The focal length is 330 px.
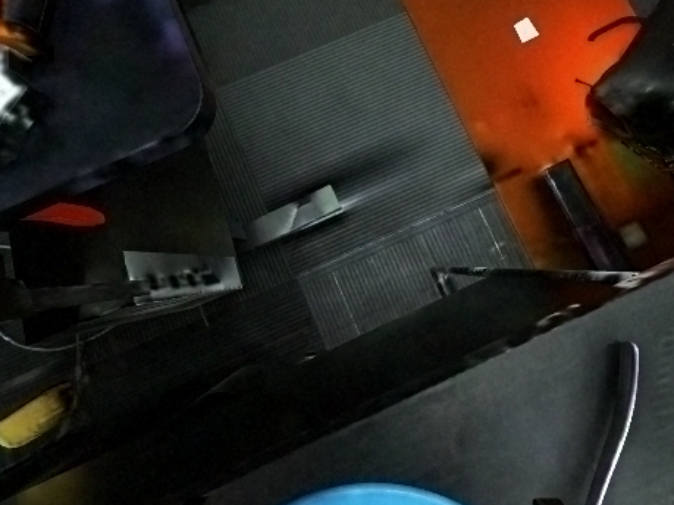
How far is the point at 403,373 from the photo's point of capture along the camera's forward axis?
0.636 ft

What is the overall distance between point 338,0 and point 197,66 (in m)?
1.043

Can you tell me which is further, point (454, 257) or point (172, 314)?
point (172, 314)

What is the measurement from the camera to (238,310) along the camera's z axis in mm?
952

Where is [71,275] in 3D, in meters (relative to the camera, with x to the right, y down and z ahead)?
(-0.281, 0.018, 0.409)

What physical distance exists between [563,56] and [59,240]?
1196 mm

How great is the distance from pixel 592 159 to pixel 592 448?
0.976 metres

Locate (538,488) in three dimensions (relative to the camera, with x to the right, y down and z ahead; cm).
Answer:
(9.0, 10.1, 13.9)

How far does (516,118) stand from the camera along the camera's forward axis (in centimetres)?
83.8

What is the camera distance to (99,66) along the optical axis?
6.40 inches

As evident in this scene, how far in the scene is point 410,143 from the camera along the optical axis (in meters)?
0.889

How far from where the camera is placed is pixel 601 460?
0.422 feet

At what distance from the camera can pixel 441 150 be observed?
0.874 meters

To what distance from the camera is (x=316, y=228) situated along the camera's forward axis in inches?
36.41

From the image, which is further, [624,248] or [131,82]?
[624,248]

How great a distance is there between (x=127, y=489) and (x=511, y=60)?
114.3 cm
